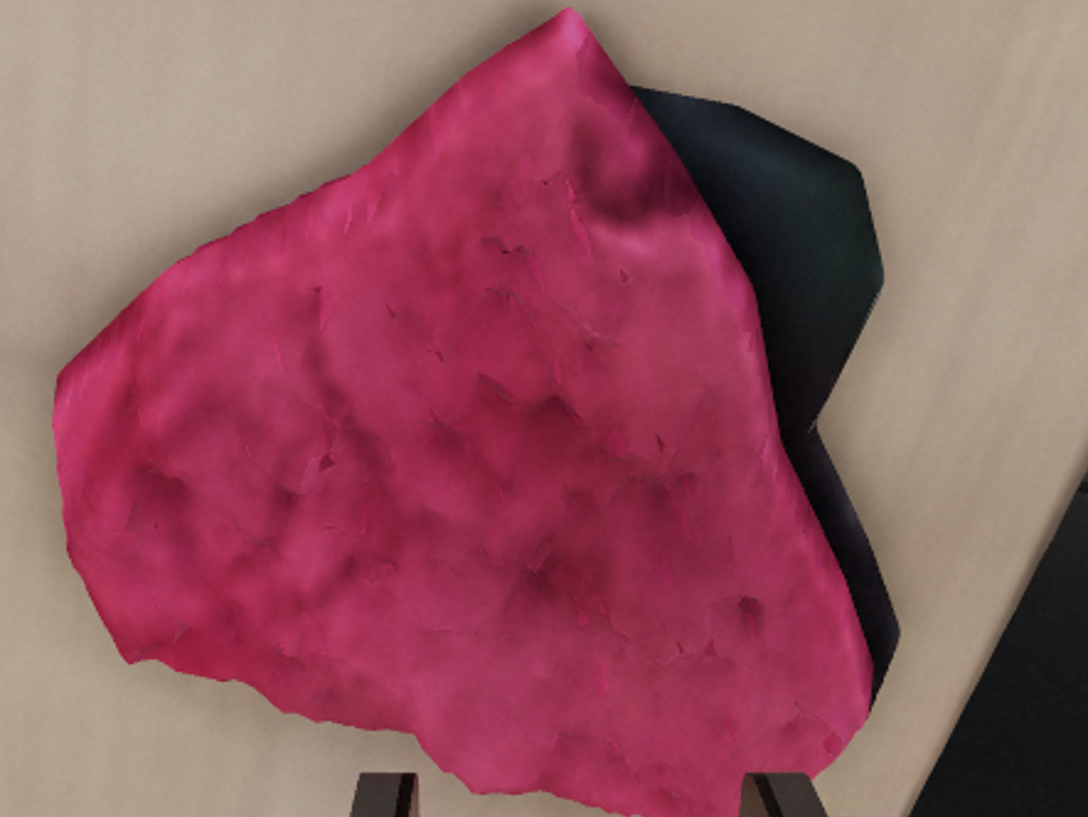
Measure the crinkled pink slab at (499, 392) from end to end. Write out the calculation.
True size ≈ 15.2 cm
Opposite edges: (170, 268), (863, 530)
Apparent size = sqrt((863 - 170)^2 + (530 - 268)^2) = 741 px
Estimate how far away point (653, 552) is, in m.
0.189
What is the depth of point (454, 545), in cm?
18.6
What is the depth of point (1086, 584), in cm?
85.7
